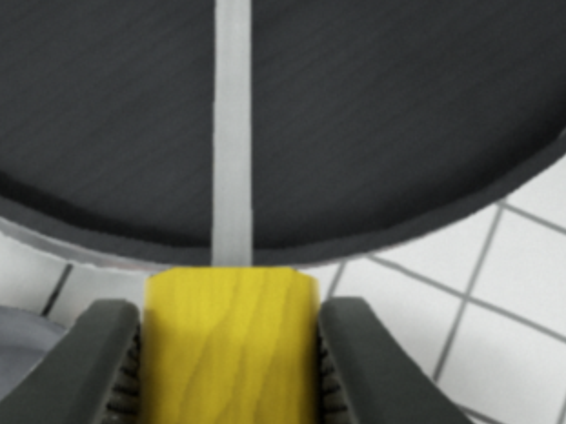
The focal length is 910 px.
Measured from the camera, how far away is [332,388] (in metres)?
0.103

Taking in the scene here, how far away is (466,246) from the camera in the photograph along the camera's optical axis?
355mm

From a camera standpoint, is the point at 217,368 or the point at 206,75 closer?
the point at 217,368

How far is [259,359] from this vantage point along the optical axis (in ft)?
0.347

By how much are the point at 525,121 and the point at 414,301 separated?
0.161 metres

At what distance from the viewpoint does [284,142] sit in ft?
0.628

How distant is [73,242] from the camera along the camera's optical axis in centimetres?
17.7

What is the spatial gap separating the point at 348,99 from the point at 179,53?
3.7cm

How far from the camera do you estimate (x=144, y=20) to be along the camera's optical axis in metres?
0.194

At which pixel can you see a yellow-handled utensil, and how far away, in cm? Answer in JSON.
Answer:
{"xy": [253, 333], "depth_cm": 10.7}

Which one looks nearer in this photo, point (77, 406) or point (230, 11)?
point (77, 406)

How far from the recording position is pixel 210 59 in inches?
7.61

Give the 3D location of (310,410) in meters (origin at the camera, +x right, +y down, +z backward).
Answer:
(0.003, 0.023, -0.106)

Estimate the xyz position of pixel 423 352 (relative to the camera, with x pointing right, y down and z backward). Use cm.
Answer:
(5.2, 5.2, -34.3)

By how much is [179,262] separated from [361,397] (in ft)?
0.307

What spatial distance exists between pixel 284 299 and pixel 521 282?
25.9 centimetres

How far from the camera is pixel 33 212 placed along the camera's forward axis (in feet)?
0.584
